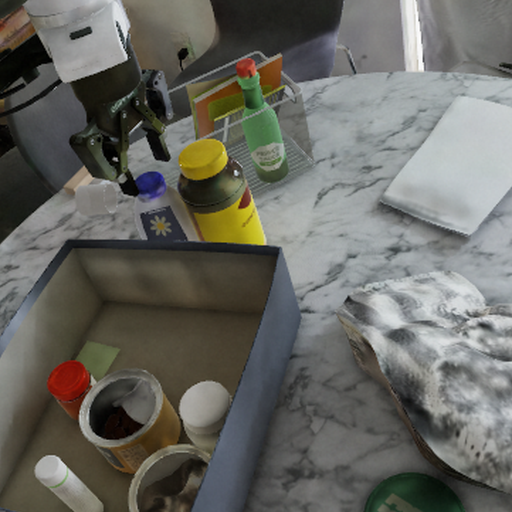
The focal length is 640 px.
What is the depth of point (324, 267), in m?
0.777
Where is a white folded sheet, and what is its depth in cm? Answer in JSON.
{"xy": [504, 146], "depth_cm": 82.5}
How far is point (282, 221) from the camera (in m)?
0.852
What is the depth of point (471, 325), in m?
0.602
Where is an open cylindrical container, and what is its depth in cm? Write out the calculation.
Position in the image: (138, 421)
Edges: (93, 444), (164, 393)
Size in pixels = √((164 - 93)² + (444 - 393)²) = 87 px
Real size ≈ 8.1 cm
Depth = focal length × real size / size in pixels = 640 × 8.1 / 87 = 59.6 cm
